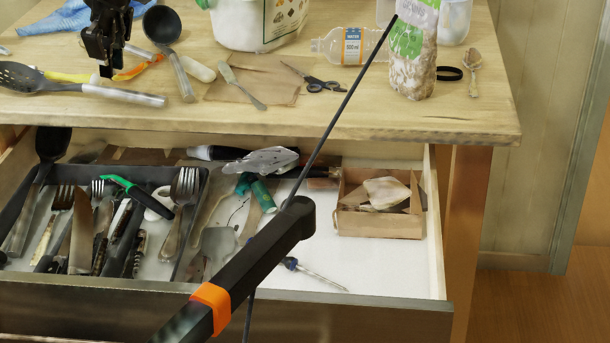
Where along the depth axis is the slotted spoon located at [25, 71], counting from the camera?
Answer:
1.33m
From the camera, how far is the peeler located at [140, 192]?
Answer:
1.32m
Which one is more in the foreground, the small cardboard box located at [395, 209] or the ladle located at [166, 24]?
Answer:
the small cardboard box
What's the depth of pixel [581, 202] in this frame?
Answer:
2.04m
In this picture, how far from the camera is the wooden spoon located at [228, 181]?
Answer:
1.38m
